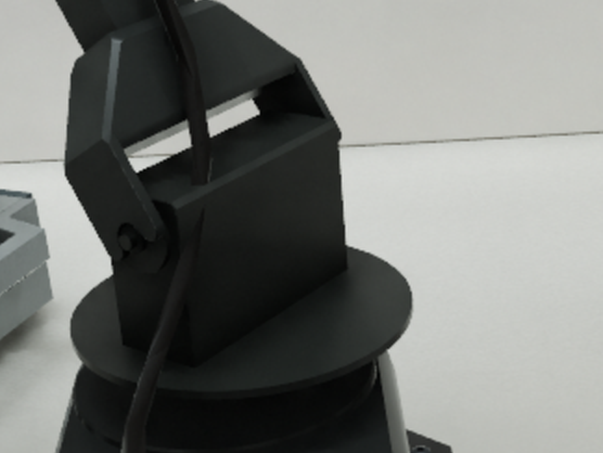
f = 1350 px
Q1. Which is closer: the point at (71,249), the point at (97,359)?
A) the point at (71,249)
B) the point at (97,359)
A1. B

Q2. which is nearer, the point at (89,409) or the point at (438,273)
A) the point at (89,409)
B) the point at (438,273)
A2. A

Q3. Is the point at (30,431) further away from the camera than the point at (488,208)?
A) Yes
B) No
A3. B

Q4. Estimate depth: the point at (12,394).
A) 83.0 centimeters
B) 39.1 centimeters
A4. A

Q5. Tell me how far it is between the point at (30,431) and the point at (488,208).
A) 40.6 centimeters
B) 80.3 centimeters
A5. A

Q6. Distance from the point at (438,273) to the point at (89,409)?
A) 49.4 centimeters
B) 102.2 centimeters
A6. A

